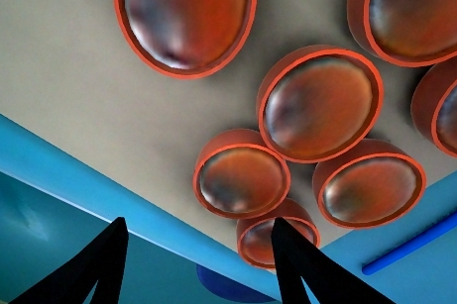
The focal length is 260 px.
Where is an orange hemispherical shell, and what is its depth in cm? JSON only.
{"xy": [244, 169], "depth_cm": 14.3}
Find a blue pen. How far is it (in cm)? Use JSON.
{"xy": [403, 251], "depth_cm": 22.2}
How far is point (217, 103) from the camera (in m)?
0.159
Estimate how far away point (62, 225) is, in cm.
133.1
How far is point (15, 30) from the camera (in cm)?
14.1
